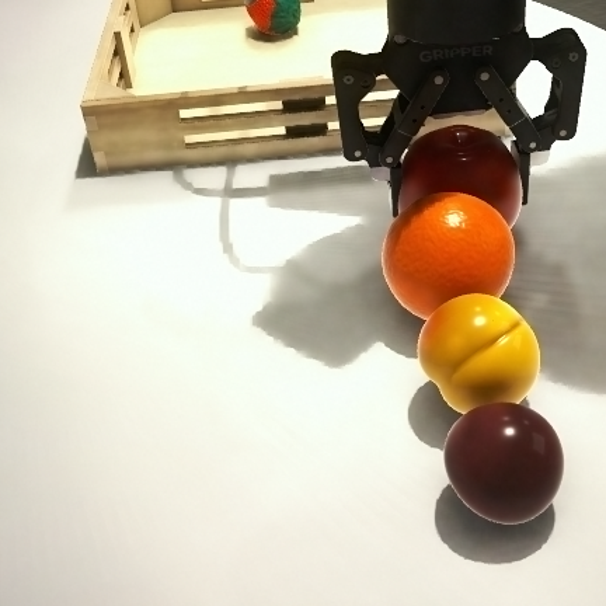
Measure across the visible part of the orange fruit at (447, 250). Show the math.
Actual size ≈ 7.1 cm
Endpoints: (382, 270), (510, 232)
Size in pixels = √((510 − 382)² + (270 − 232)²) = 134 px
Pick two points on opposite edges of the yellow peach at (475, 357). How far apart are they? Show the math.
Actual size ≈ 5.2 cm
Endpoints: (437, 386), (524, 321)
Size in pixels = √((524 − 437)² + (386 − 321)²) = 109 px
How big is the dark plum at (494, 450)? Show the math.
Actual size ≈ 5.3 cm
Endpoints: (460, 416), (548, 504)
Size in pixels = √((548 − 460)² + (504 − 416)²) = 124 px
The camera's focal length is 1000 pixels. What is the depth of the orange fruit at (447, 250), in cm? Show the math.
Distance = focal length × actual size ÷ size in pixels = 1000 × 7.1 ÷ 134 = 53.0 cm
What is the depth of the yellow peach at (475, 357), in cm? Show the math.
Distance = focal length × actual size ÷ size in pixels = 1000 × 5.2 ÷ 109 = 47.7 cm
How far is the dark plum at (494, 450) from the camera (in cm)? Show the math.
Distance = focal length × actual size ÷ size in pixels = 1000 × 5.3 ÷ 124 = 42.7 cm
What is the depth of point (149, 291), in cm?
60.5
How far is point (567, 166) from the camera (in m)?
0.683
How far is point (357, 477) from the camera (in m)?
0.478
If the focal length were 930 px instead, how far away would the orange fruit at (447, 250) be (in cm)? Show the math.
Distance = focal length × actual size ÷ size in pixels = 930 × 7.1 ÷ 134 = 49.3 cm
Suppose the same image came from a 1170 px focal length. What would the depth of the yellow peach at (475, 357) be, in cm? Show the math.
Distance = focal length × actual size ÷ size in pixels = 1170 × 5.2 ÷ 109 = 55.8 cm
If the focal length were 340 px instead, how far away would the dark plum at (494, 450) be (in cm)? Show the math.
Distance = focal length × actual size ÷ size in pixels = 340 × 5.3 ÷ 124 = 14.5 cm
